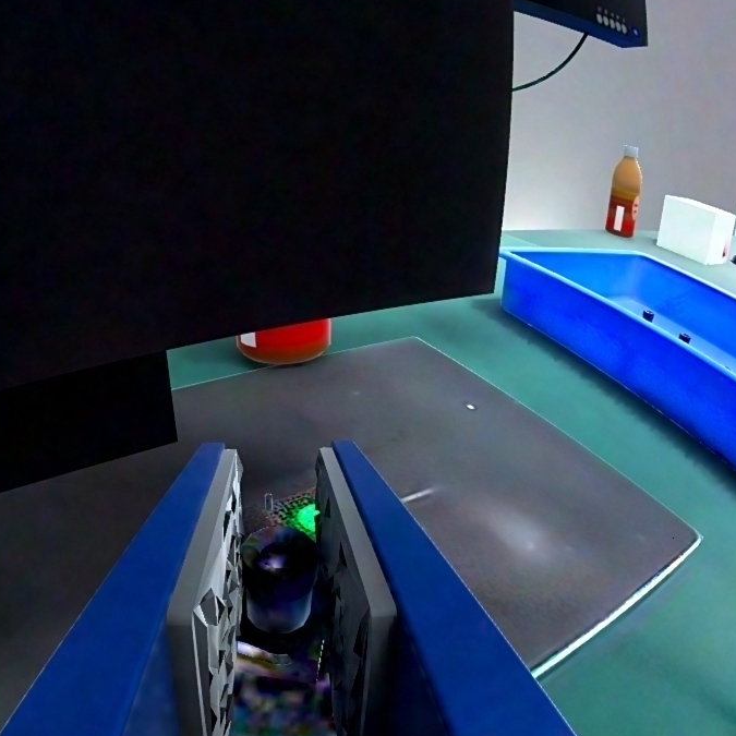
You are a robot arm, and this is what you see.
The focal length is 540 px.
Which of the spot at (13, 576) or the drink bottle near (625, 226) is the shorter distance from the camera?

Should be the spot at (13, 576).

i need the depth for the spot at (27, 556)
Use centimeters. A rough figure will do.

20 cm, roughly.

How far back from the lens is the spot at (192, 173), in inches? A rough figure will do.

About 5 in from the camera.

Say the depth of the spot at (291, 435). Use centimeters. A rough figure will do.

Close to 31 cm.

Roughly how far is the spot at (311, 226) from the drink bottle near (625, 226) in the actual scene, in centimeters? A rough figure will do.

About 112 cm.

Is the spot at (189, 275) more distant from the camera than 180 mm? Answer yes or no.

no

